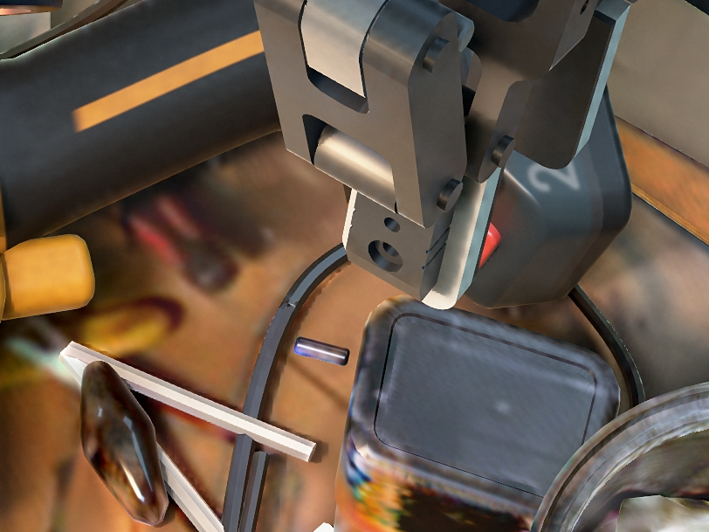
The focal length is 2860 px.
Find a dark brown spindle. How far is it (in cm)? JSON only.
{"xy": [114, 447], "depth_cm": 66.3}
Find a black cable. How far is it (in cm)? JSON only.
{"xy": [258, 401], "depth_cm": 68.3}
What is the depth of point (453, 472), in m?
0.62
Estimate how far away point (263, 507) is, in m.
0.68
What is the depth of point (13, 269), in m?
0.64
